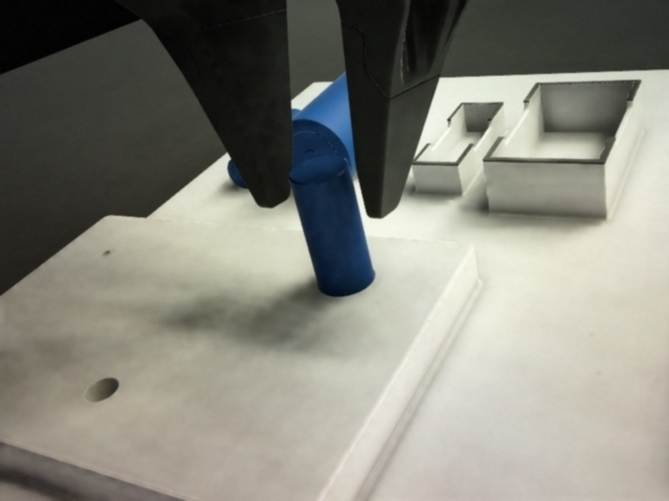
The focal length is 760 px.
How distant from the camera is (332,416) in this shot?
0.171m

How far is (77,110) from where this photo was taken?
1.625ft

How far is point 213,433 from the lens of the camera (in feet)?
0.574

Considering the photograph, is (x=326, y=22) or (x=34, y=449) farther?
(x=326, y=22)

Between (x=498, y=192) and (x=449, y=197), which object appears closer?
(x=498, y=192)

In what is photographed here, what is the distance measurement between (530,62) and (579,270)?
0.202m

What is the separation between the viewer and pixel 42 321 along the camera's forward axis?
0.235 meters

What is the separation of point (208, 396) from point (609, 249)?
0.410 feet

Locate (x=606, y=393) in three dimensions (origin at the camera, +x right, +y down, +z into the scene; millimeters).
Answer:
(64, 34, 177)

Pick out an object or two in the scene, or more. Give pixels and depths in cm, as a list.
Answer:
- blue cylinder (313, 182): 19.4 cm

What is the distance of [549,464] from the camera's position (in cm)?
16.4

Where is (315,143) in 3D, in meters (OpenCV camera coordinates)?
(-0.007, -0.040, 0.285)

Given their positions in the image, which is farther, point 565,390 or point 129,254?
point 129,254

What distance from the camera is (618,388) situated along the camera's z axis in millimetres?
178

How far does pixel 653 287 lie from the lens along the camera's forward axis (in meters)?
0.207

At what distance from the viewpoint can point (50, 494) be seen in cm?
18.9

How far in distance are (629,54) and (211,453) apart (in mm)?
300

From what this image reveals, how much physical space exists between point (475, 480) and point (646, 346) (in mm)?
59
